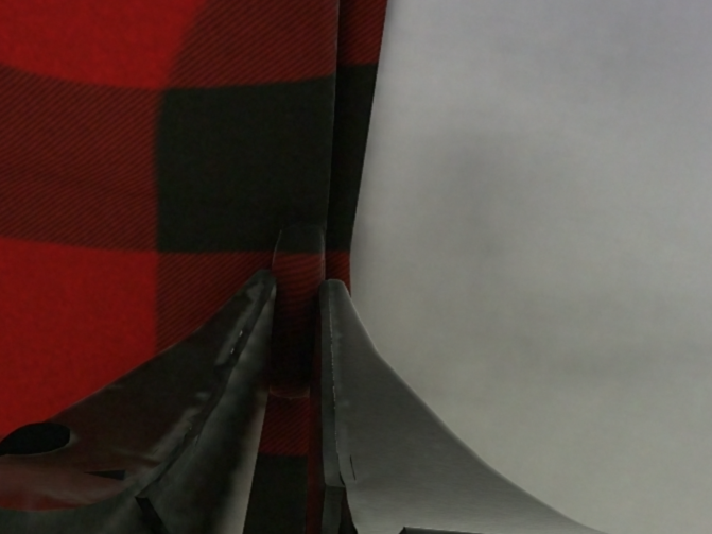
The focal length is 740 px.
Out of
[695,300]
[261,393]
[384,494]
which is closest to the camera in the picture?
[384,494]

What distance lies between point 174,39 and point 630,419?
125 mm

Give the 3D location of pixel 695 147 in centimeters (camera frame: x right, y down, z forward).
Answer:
(6.7, -2.4, 14.7)

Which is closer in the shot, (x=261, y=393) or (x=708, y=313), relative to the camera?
(x=261, y=393)

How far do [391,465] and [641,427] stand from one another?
117mm

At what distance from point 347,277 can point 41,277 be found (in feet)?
0.20

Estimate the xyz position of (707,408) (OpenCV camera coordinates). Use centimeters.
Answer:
(7.8, 3.1, 16.4)

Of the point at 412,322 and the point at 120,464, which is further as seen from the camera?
the point at 412,322

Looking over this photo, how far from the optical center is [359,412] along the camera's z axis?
84mm

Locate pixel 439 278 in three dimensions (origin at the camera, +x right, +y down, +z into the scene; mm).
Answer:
(18, 3, 160)

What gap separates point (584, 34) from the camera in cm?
14.2

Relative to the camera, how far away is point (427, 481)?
0.215ft

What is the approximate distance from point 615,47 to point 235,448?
4.05 inches

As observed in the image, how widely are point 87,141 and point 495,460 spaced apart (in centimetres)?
11.3

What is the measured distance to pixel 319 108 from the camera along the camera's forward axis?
0.14 meters

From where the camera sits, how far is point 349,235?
154 mm

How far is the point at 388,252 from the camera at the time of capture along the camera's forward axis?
0.16 meters

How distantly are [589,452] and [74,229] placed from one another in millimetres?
123

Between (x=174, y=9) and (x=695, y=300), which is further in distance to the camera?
(x=695, y=300)

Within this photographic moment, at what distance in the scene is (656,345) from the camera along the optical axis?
0.16m

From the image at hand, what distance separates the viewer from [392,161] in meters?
0.15

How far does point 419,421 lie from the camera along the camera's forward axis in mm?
82

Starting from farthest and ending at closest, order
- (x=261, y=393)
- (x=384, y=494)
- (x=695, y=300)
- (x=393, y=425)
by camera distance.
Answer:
(x=695, y=300) > (x=261, y=393) > (x=393, y=425) > (x=384, y=494)
